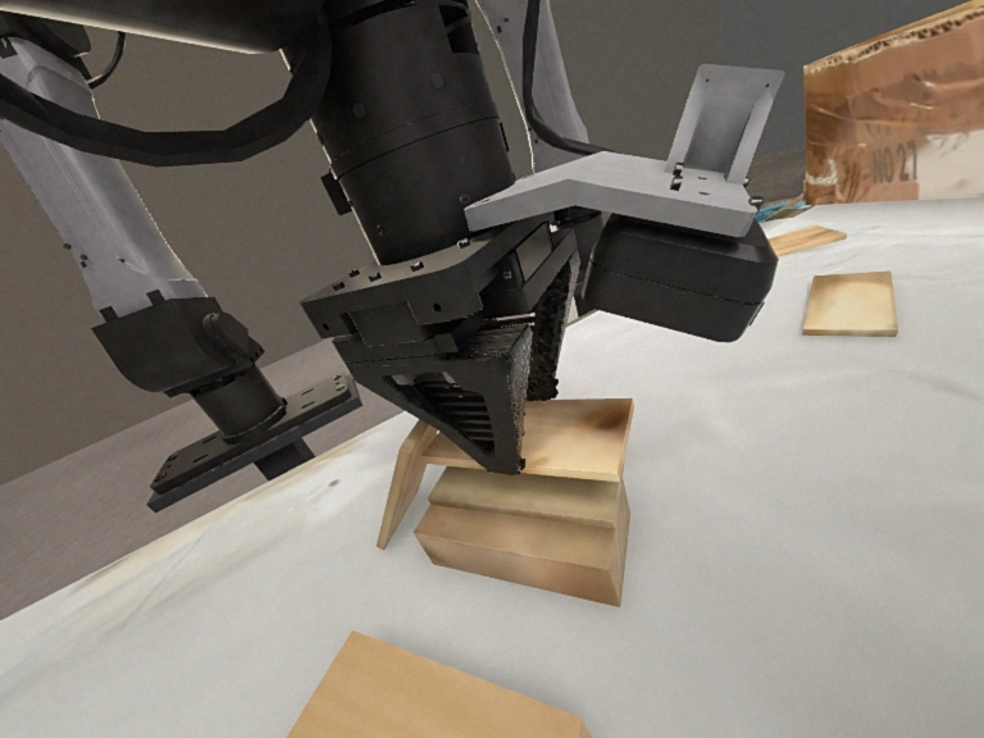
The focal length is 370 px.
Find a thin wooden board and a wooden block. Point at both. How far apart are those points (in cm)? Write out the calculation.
Thin wooden board: pixel (591, 433), depth ≈ 16.3 cm
Wooden block: pixel (459, 534), depth ≈ 18.3 cm
Offset in the image plane ≈ 8.0 cm
Depth offset = 18.3 − 16.3 = 2.0 cm
Total distance = √(offset in the image plane² + depth offset²) = √(8.0² + 2.0²) = 8.2 cm
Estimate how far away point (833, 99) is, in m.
0.408
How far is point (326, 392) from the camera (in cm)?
41.5
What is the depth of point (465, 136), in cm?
10.6
